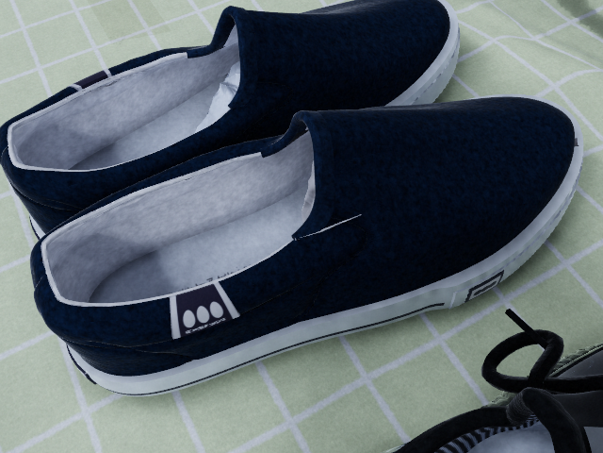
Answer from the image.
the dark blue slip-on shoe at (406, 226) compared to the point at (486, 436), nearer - the point at (486, 436)
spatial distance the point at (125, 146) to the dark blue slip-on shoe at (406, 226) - 16.3 centimeters
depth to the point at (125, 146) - 28.8 centimeters
